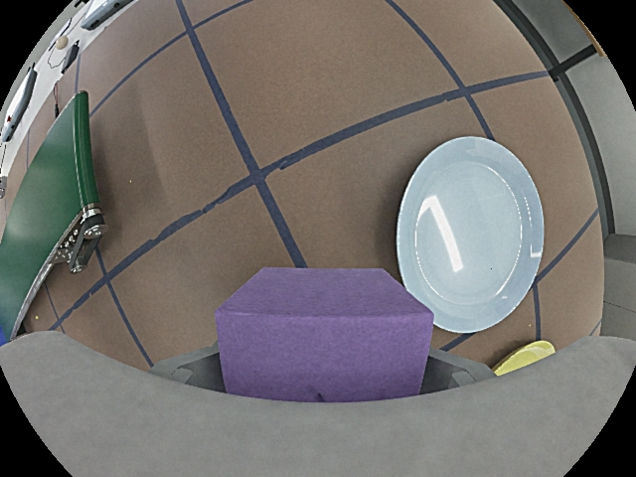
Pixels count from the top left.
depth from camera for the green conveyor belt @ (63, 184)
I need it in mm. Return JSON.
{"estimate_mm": 133}
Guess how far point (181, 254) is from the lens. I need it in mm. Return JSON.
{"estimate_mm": 205}
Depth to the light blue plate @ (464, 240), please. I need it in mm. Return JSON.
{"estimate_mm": 193}
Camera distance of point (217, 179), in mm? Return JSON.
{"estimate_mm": 199}
